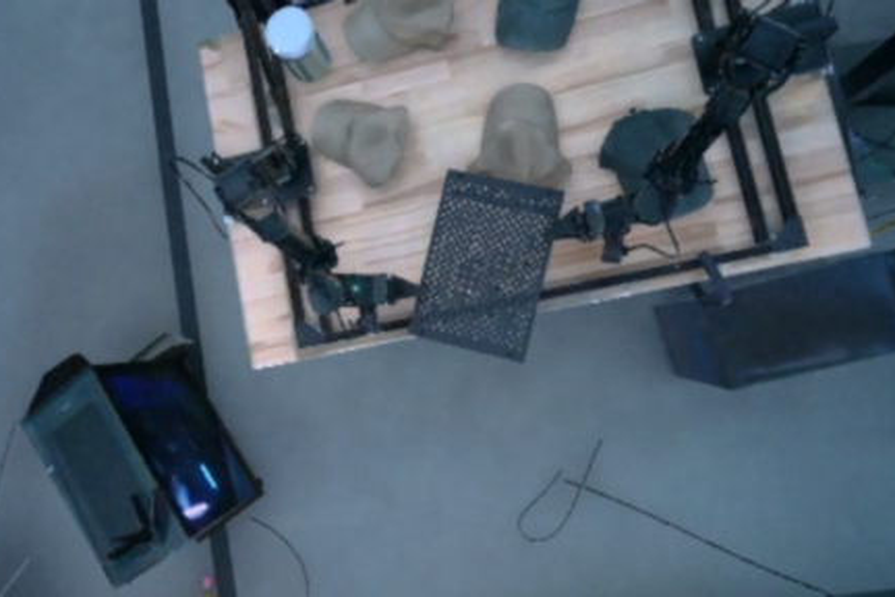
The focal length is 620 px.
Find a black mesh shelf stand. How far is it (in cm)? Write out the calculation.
Position in the image: (535, 191)
Edge pixels: (465, 348), (506, 180)
Apparent size = √((506 - 465)² + (348 - 180)²) = 173 px
Actual size ≈ 31.8 cm
Depth = focal length · actual size / apparent size = 620 · 31.8 / 173 = 114.0 cm
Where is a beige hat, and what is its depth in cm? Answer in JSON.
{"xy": [349, 144], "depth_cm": 130.6}
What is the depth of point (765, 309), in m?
1.48
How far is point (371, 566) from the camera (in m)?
2.11
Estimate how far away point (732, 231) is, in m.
1.20
